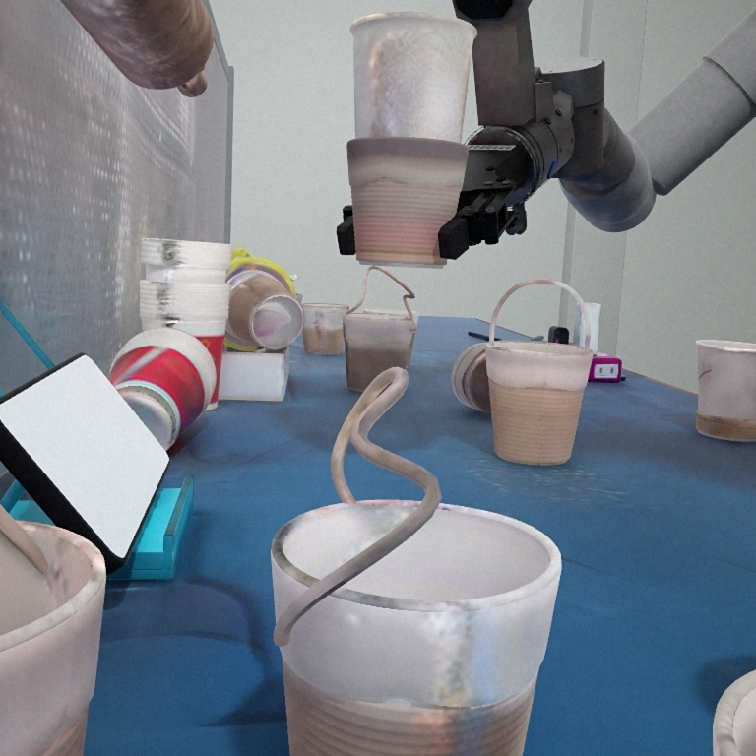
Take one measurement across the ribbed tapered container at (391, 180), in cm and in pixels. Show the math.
Actual size ≈ 6.8 cm
Edges: (402, 266), (408, 136)
Apparent size = sqrt((408 - 402)^2 + (266 - 136)^2) = 130 px
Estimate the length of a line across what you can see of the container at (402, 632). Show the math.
Actual size ≈ 6.4 cm
Edges: (271, 561), (560, 561)
Apparent size = 560 - 271 = 289 px
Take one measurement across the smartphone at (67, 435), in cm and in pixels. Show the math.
Actual size ≈ 7.3 cm
Edges: (23, 384), (143, 523)
Apparent size = sqrt((143 - 23)^2 + (523 - 384)^2) = 184 px
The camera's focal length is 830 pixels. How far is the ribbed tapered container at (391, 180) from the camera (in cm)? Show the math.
Distance = focal length * actual size / apparent size = 830 * 6.8 / 130 = 43.4 cm
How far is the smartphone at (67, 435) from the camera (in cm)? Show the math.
Distance = focal length * actual size / apparent size = 830 * 7.3 / 184 = 32.9 cm
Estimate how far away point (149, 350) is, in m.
0.560
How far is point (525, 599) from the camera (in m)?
0.169
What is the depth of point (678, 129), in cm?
88.7
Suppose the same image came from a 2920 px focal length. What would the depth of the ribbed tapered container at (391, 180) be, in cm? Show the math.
Distance = focal length * actual size / apparent size = 2920 * 6.8 / 130 = 152.7 cm
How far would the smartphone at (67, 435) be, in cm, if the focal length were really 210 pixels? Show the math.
Distance = focal length * actual size / apparent size = 210 * 7.3 / 184 = 8.3 cm
